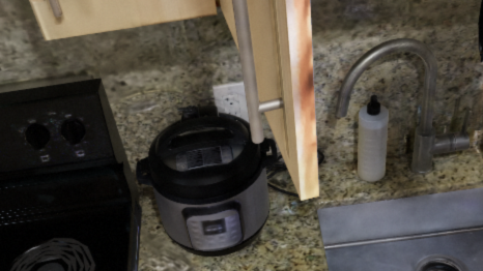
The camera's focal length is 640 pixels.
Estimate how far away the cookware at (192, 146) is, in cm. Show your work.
True size ≈ 18.6 cm
Opposite edges: (166, 126), (242, 184)
Size in pixels = sqrt((242 - 166)^2 + (184 - 126)^2) = 96 px
Depth = focal length * true size / size in pixels = 640 * 18.6 / 96 = 124.0 cm
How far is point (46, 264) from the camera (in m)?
1.320
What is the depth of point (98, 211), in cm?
141.0
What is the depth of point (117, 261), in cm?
130.2
